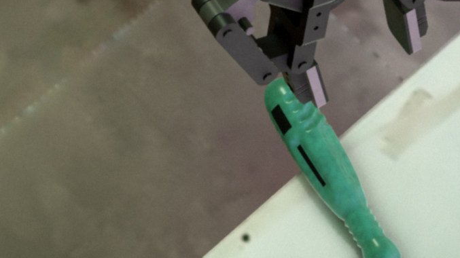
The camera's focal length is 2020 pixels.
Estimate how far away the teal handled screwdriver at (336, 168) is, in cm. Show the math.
Actual size ≈ 2.5 cm
Edges: (311, 185), (350, 160)
Size in the image = √((350 - 311)² + (185 - 160)²) = 46 px
Depth = focal length · actual size / size in the image = 2020 · 2.5 / 46 = 109.8 cm
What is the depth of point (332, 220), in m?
1.10
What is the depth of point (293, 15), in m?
0.94
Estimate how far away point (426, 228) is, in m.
1.09
